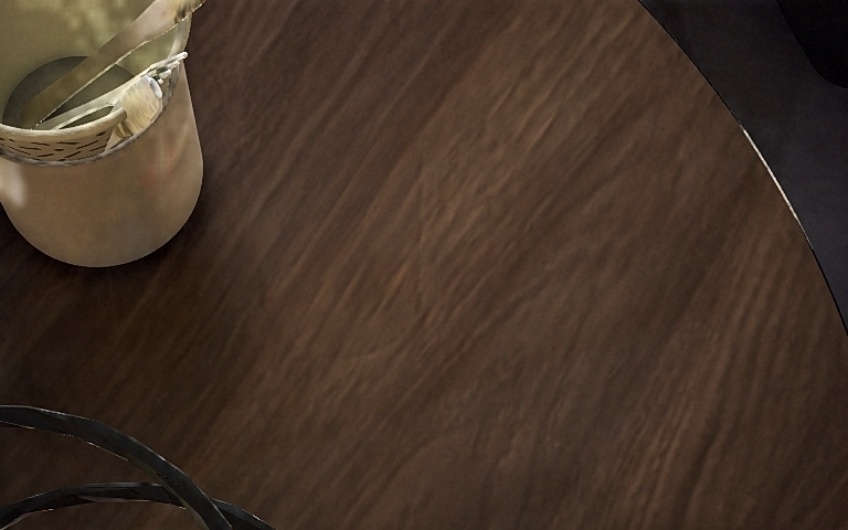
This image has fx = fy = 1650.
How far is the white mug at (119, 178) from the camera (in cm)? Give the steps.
Physical span ≈ 7.6 cm
Edges: (16, 229), (198, 140)
Span in the image = √((198 - 16)² + (229 - 140)²) = 203 px
Distance = focal length × physical span / span in the image = 1650 × 7.6 / 203 = 61.8 cm
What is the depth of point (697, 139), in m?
0.669
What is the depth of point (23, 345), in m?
0.627
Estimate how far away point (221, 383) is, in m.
0.625
